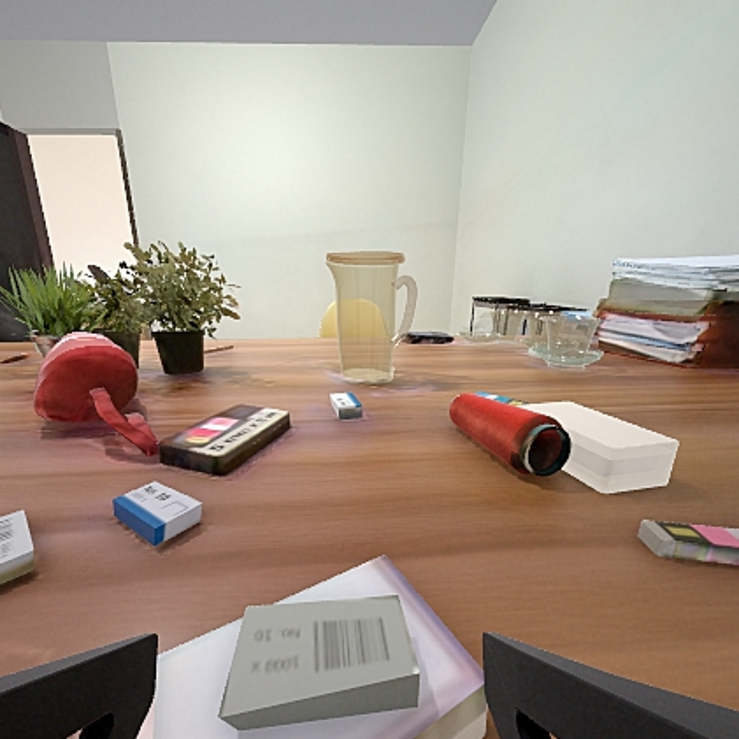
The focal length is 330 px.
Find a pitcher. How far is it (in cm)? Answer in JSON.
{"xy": [362, 360], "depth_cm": 52.3}
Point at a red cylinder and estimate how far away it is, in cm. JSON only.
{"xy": [520, 448], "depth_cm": 25.7}
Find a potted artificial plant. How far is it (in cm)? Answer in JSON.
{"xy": [174, 343], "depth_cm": 57.7}
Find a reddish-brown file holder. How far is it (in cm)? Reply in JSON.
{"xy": [717, 339], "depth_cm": 61.1}
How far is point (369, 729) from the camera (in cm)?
9.4
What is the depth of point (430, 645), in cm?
11.6
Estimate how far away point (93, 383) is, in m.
0.357
